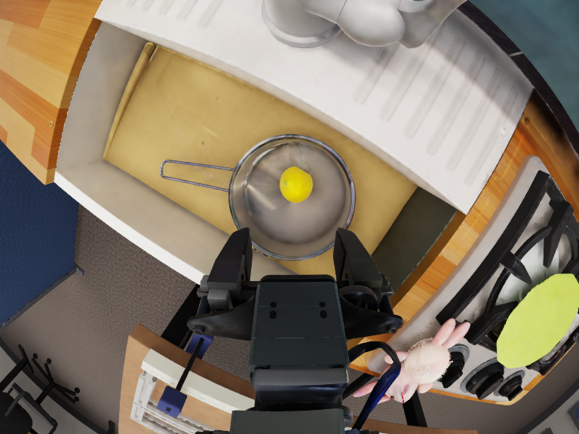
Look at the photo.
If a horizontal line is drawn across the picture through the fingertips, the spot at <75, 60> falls above it.
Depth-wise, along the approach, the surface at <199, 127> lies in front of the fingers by 11.8 cm.
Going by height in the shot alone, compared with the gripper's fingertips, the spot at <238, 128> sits higher.
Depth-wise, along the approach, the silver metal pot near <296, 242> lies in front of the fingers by 7.0 cm.
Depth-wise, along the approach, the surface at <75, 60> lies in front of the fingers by 5.1 cm.
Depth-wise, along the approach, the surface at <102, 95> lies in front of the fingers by 9.6 cm.
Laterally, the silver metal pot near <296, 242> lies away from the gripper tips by 0.4 cm to the right.
